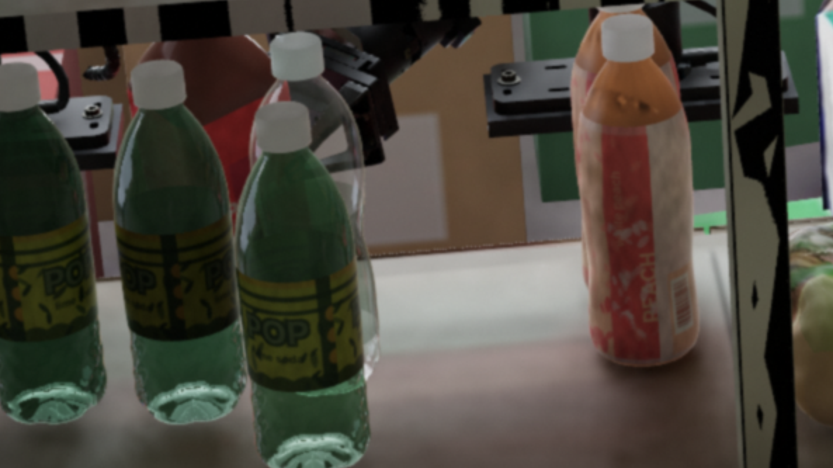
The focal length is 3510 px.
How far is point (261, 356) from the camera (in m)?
1.92
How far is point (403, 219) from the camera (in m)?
3.87
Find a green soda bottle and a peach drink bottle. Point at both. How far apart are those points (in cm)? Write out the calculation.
Green soda bottle: at (159, 255), depth ≈ 196.7 cm
Peach drink bottle: at (639, 182), depth ≈ 199.7 cm
Difference in the image plane ≈ 27.3 cm
Depth difference = 199.7 - 196.7 = 3.0 cm
Total distance = √(difference in the image plane² + depth difference²) = √(27.3² + 3.0²) = 27.5 cm
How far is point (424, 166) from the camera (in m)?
3.85
